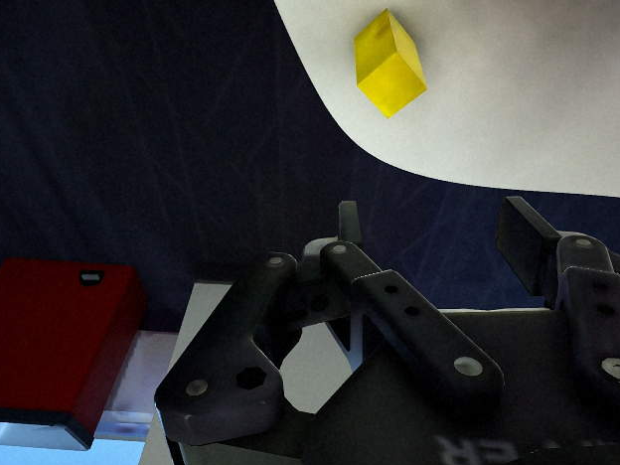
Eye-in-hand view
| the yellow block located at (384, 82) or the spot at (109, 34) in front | The yellow block located at (384, 82). |
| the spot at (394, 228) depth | 147.3 cm. |
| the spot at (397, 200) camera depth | 137.7 cm. |
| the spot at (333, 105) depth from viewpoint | 31.2 cm. |
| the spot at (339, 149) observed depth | 124.4 cm. |
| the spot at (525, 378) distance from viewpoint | 7.9 cm. |
